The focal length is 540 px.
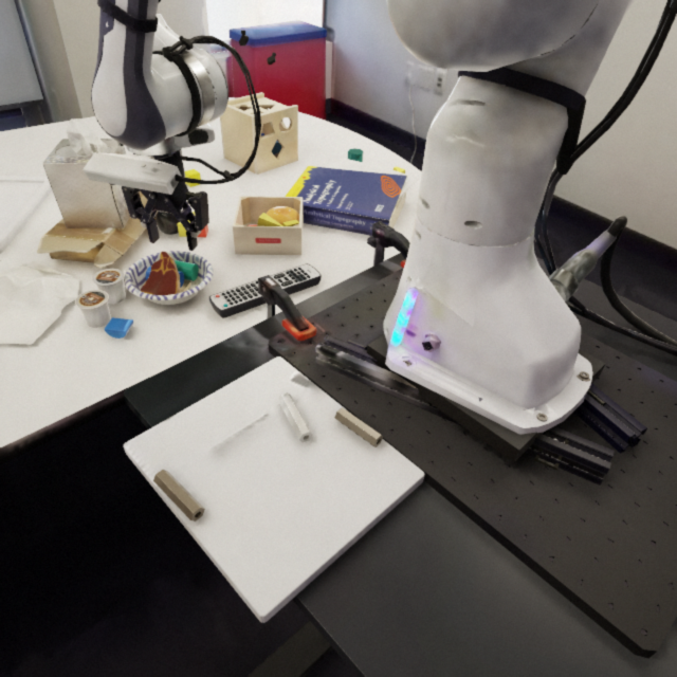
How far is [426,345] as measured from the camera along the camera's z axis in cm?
52.1

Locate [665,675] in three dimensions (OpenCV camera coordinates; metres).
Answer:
(0.236, 0.243, 0.388)

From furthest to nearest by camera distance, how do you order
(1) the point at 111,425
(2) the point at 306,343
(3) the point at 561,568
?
(1) the point at 111,425 → (2) the point at 306,343 → (3) the point at 561,568

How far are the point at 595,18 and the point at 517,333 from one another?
243 mm

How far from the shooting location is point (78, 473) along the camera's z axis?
153.9cm

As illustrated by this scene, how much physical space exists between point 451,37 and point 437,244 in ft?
0.622

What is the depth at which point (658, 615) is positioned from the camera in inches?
16.05

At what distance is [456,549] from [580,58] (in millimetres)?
401

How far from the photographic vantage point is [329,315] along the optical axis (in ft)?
2.199

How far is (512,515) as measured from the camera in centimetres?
46.7

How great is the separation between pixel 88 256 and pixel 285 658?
35.58 inches

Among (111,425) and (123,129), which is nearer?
(123,129)

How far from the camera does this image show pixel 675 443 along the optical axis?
53.5 centimetres

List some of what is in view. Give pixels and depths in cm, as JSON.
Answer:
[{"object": "white tray", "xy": [259, 524], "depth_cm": 45.2}, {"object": "small white container", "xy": [115, 284], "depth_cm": 90.3}, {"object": "remote control", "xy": [225, 298], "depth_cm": 91.7}, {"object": "small wooden box", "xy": [292, 243], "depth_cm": 105.3}]

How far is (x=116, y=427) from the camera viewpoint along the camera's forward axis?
1.669m

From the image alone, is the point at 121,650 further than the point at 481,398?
Yes

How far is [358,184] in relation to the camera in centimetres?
120.9

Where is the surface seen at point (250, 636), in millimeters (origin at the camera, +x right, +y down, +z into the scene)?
(-202, 680, 1230)
